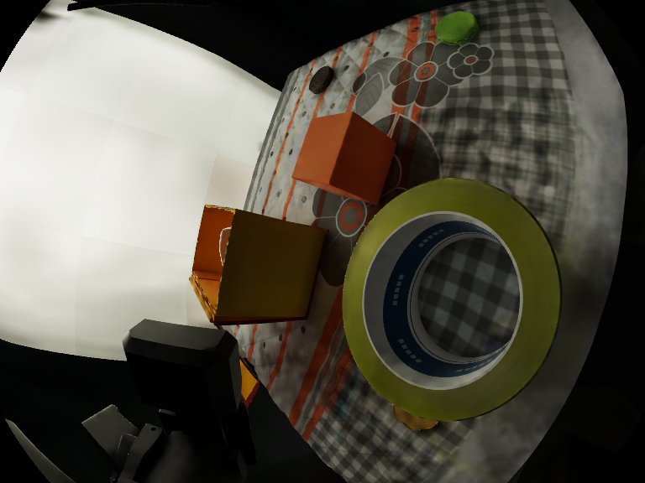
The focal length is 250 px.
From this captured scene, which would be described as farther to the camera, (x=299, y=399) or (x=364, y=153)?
(x=299, y=399)

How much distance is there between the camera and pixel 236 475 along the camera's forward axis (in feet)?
0.295

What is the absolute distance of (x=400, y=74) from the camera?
0.686 feet

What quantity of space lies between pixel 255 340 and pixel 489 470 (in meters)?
0.324

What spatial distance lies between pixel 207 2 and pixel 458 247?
1.904ft

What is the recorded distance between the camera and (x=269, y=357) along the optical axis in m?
0.304

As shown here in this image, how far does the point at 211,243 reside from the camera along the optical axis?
12.14 inches

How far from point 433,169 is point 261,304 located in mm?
187

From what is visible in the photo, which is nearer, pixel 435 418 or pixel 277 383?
pixel 435 418

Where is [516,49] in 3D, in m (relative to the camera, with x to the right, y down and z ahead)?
(0.154, -0.154, 0.114)

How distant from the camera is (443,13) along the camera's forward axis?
16.7 cm

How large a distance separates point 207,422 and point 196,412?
0.025m

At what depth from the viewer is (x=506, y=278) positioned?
12.1cm

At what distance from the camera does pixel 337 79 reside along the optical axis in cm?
29.4

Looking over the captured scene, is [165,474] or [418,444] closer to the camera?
[165,474]

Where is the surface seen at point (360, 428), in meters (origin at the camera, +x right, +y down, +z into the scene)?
(0.034, 0.165, 0.176)

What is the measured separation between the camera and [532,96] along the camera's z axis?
11.0 centimetres
